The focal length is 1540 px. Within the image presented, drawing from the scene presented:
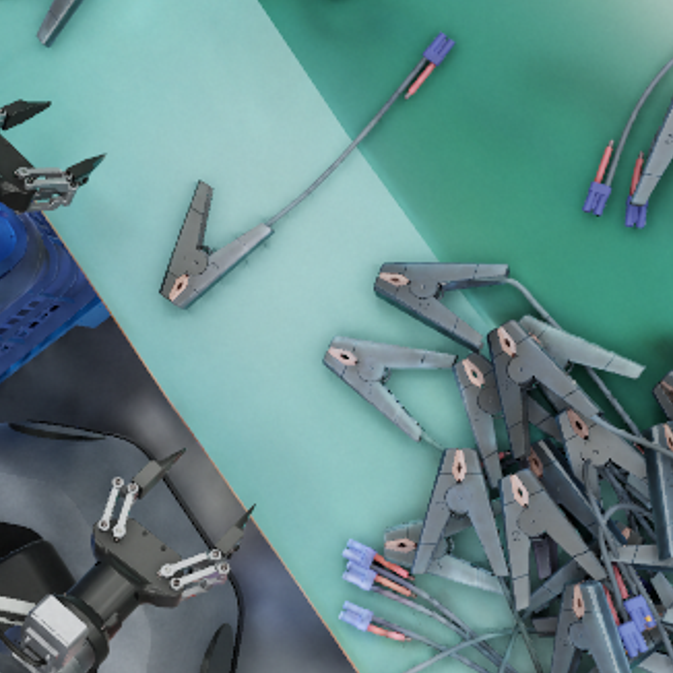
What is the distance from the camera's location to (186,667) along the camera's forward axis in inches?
79.10

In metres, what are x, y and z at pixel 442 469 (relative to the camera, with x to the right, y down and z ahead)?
(0.096, 0.120, 1.403)

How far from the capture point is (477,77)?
1.459m

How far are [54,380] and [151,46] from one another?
898 millimetres

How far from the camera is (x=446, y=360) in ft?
4.691

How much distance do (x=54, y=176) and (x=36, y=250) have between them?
55.8 cm

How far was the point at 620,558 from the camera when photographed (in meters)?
1.358

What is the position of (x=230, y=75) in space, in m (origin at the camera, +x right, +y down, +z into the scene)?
(-0.104, -0.256, 1.503)

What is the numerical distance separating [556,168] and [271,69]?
293 mm

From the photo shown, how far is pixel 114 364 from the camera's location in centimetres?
229.3

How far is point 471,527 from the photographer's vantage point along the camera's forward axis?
1439mm

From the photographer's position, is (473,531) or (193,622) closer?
(473,531)

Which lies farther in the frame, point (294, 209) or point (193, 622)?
point (193, 622)

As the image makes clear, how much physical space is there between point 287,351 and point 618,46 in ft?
1.384

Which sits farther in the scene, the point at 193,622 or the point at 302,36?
the point at 193,622

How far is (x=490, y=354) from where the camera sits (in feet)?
4.590

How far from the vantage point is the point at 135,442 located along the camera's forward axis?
222.0 cm
